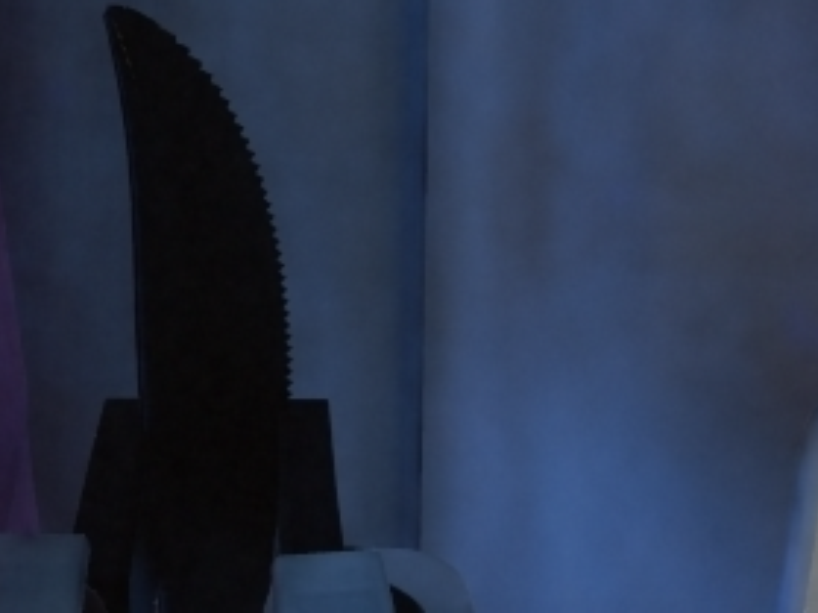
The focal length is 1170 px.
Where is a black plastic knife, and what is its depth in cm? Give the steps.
Pixel: (206, 508)
Endpoints: (135, 312), (284, 298)
Span in pixels = √((284 - 135)² + (312 - 298)²) = 150 px
Real span ≈ 1.8 cm
Depth = focal length · real span / span in pixels = 1170 · 1.8 / 150 = 14.0 cm
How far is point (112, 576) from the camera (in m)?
0.115
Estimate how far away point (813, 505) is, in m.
0.130
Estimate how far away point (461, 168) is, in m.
0.192
